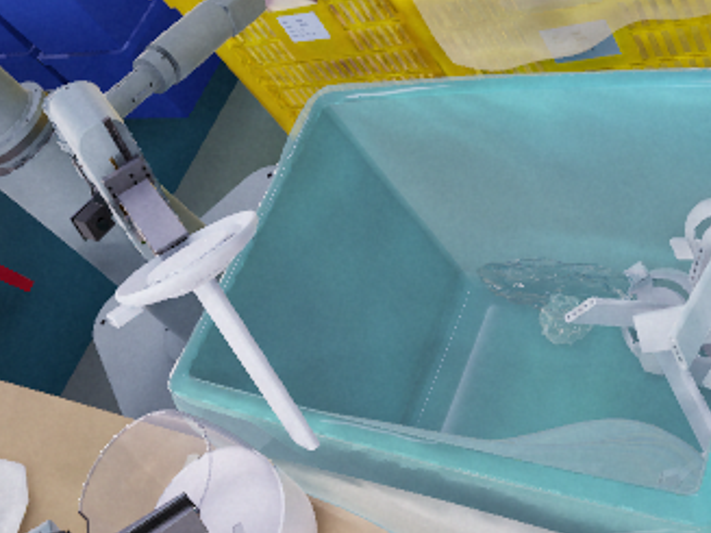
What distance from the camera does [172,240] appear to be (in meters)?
0.755

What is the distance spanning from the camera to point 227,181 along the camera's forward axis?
2.538 meters

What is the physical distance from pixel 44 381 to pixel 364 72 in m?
1.359

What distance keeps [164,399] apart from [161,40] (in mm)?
794

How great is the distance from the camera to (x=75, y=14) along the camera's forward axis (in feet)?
8.262

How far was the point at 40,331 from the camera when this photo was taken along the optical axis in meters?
2.585

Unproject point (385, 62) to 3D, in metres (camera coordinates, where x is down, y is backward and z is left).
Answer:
(-0.318, -1.494, -0.047)

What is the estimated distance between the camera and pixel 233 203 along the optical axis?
1890mm

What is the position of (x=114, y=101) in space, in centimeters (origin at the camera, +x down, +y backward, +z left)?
(-17.6, -102.4, 25.7)

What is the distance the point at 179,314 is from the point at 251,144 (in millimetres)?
1049

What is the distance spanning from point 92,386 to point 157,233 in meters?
1.694

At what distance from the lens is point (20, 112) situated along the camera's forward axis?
1.332m

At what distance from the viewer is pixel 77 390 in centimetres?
237.8

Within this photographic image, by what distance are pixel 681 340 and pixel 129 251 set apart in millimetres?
870

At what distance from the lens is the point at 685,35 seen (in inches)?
44.91

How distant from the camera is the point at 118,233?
1.463 metres

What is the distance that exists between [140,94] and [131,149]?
9.88 inches

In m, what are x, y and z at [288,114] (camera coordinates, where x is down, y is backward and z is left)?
(-0.271, -1.712, 0.120)
